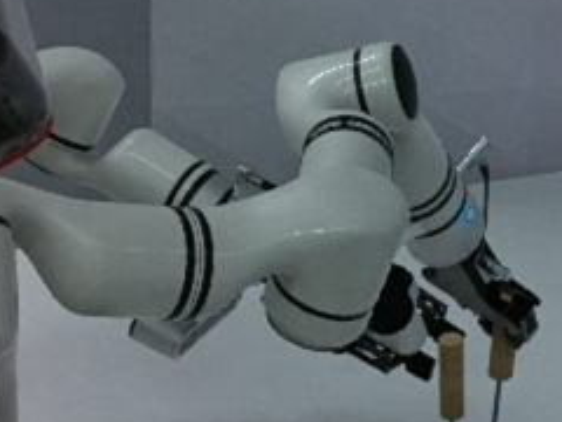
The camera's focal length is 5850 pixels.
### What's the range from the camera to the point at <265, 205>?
3.58 meters or so.

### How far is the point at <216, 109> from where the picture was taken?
4.62 meters, roughly.

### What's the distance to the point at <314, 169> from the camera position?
3.68 meters, roughly.

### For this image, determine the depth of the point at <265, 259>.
Roughly 3.57 meters from the viewpoint.

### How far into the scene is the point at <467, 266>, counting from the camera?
Around 3.96 meters.

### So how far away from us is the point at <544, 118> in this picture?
About 4.66 meters.

